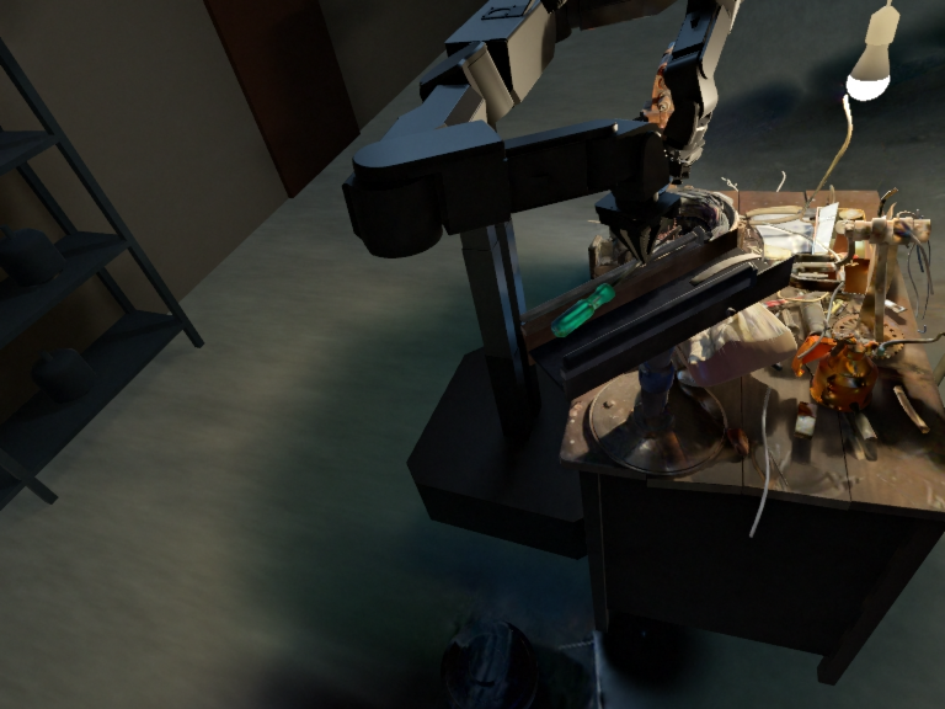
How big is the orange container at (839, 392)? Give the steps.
Physical size ~ 12.8 cm
Opposite edges: (831, 409), (862, 343)
Apparent size = sqrt((862 - 831)**2 + (409 - 343)**2) = 73 px
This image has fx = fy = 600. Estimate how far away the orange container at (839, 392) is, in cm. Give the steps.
Depth = focal length * physical size / apparent size = 600 * 12.8 / 73 = 105.2 cm
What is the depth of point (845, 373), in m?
1.016
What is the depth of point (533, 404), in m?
1.835
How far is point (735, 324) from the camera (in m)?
1.041
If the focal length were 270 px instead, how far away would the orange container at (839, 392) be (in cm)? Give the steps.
Depth = focal length * physical size / apparent size = 270 * 12.8 / 73 = 47.3 cm
